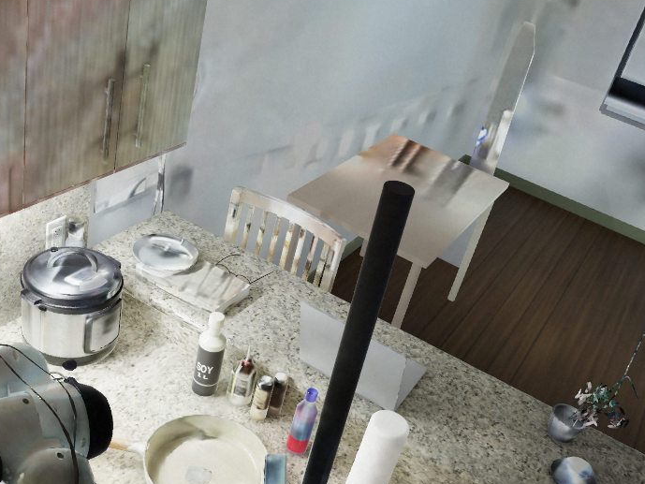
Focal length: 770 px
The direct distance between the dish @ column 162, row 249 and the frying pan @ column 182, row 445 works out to 0.6 m.
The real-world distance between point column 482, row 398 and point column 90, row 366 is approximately 1.0 m.
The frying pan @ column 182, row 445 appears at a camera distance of 1.8 m.
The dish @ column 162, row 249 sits 2.2 m from the camera.
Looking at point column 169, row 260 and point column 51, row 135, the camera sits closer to point column 51, row 135.
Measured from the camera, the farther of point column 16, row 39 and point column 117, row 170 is point column 117, row 170.
